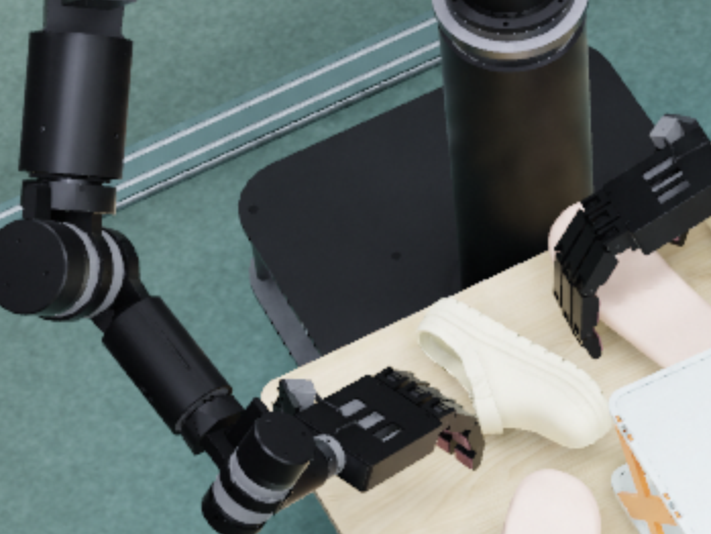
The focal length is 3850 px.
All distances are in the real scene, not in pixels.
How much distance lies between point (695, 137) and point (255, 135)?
4.067 feet

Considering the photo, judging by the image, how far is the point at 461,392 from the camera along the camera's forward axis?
14.547 feet

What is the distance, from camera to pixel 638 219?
426.8 centimetres

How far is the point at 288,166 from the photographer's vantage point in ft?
16.19

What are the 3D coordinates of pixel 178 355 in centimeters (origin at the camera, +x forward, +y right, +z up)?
(393.5, -18.1, -9.0)

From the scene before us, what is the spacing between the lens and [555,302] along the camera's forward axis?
14.749ft

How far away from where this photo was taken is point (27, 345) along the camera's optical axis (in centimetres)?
529.2

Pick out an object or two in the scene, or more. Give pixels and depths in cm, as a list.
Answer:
- cream clog (481,349): 435.9 cm

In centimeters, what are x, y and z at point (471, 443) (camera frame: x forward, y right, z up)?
(423.6, 12.8, -19.4)

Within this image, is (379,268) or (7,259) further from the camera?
(379,268)

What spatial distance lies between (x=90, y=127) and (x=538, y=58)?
0.61 metres

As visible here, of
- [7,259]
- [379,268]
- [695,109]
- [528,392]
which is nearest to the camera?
[7,259]

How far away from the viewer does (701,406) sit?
13.764ft

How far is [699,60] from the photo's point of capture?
5.49m

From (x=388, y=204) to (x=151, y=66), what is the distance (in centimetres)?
77.4

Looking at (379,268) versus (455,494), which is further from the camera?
(379,268)

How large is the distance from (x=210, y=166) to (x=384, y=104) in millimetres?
265

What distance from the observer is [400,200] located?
489.1 cm
